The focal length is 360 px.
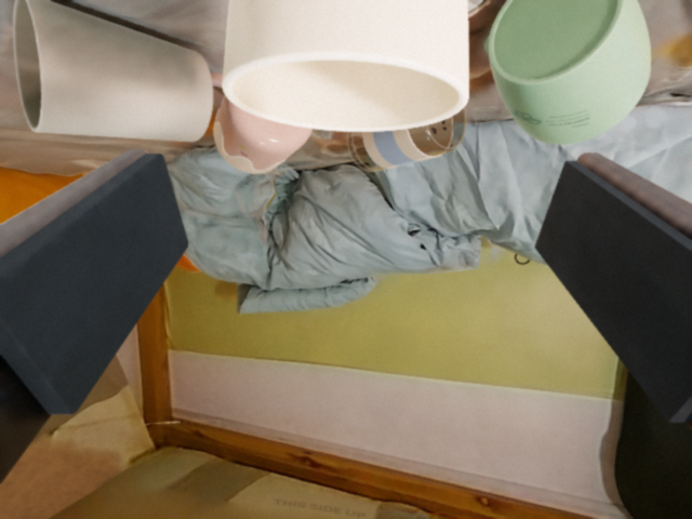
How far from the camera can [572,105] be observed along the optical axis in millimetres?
232

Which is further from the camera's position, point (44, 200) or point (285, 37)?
point (285, 37)

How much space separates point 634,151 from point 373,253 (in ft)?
1.41

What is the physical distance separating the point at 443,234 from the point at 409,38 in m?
0.64

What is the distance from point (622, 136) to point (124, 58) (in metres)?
0.48

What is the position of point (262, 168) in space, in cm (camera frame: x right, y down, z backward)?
(-8.9, -9.7, -38.6)

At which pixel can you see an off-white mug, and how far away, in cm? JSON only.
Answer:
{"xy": [72, 55], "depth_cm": 22.0}

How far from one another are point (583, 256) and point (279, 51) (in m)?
0.08

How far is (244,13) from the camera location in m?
0.10

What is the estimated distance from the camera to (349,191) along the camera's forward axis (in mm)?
685

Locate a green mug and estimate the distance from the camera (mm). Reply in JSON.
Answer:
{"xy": [575, 55], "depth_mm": 208}

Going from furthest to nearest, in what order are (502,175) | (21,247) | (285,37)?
(502,175), (285,37), (21,247)

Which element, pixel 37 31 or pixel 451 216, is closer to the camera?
pixel 37 31

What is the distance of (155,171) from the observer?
2.69 inches

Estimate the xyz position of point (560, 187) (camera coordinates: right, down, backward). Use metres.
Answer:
(0.042, -0.014, -0.072)

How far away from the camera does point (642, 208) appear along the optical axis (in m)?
0.05

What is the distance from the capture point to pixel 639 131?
39.4 cm

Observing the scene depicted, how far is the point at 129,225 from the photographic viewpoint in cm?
6.0

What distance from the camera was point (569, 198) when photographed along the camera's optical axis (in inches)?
2.72
